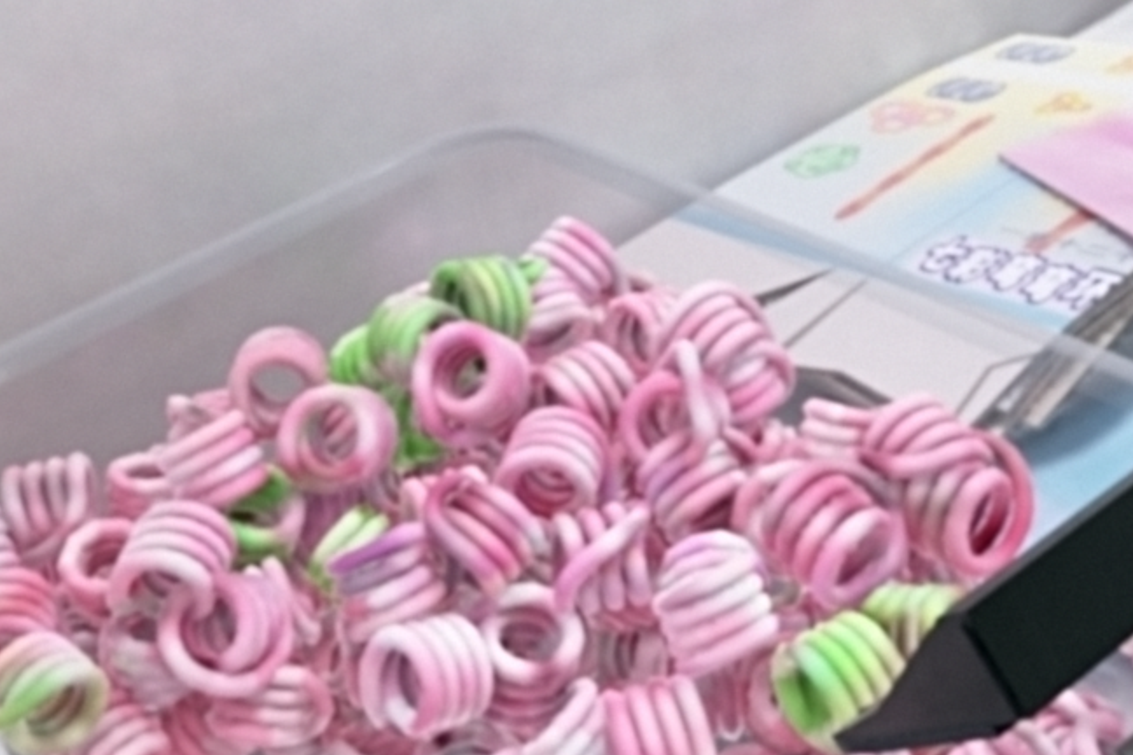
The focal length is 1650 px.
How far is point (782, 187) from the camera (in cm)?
85.4
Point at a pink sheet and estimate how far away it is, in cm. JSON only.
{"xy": [1126, 168], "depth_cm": 76.7}
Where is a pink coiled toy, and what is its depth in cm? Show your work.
Pixel: (488, 423)
Edges: (440, 441), (494, 333)
Size in the image = sqrt((494 - 440)^2 + (441 - 333)^2) = 121 px
Physical size: about 4.3 cm
Depth = focal length * physical size / size in the image = 1650 * 4.3 / 121 = 58.6 cm
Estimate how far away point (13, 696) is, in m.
0.517
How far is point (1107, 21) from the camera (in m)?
1.039
